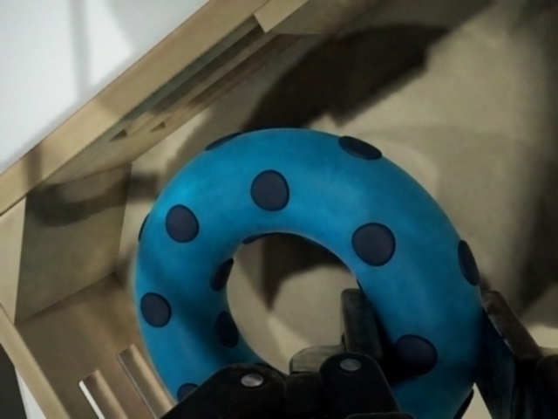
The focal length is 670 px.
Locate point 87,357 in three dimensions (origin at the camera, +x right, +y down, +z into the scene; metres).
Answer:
(-0.061, 0.047, 0.214)

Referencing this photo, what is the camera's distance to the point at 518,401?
5.33 inches

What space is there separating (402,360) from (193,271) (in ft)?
0.193

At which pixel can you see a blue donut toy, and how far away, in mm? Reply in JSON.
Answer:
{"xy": [317, 179], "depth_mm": 154}

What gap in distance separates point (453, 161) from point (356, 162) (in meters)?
0.046

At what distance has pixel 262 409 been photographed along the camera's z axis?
0.115 m

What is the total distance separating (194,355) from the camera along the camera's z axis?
18.2 cm

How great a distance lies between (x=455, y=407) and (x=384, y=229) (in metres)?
0.048

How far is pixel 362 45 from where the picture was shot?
0.190 meters

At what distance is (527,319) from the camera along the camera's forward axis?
190 millimetres

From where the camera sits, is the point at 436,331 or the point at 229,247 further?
the point at 229,247

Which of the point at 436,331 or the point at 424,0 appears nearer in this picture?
the point at 436,331

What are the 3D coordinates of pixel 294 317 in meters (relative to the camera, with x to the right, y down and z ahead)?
(0.005, 0.035, 0.219)

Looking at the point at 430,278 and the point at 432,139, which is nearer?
the point at 430,278

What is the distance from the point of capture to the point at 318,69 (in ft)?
0.644

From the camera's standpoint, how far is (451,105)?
18.4 cm

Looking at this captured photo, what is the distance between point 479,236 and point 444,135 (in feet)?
0.100

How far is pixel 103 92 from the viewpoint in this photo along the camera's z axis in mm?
166
